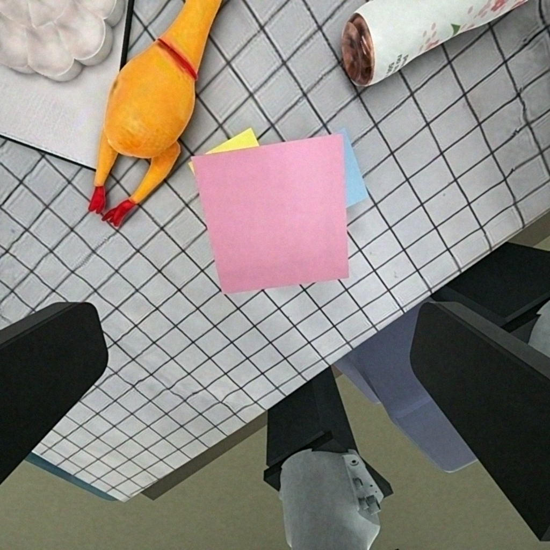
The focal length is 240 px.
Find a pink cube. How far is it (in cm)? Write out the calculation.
Pixel: (252, 229)
Edges: (266, 144), (288, 285)
Span in pixels = √((288 − 266)² + (285 − 144)²) = 143 px
Physical span ≈ 7.0 cm
Distance from the camera = focal length × physical span / span in pixels = 240 × 7.0 / 143 = 11.7 cm
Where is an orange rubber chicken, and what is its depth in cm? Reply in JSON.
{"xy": [153, 113], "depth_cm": 23.7}
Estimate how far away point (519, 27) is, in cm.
26.8
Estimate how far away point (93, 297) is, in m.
0.37
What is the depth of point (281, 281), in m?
0.13
